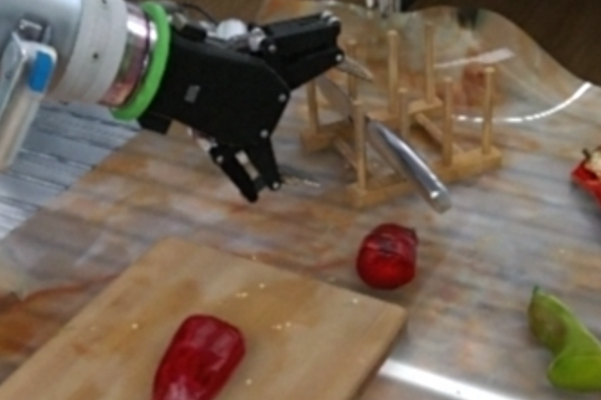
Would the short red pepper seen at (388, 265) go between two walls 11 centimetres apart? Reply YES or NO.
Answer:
YES.
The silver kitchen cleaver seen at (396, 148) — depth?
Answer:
Looks like 82.7 centimetres.
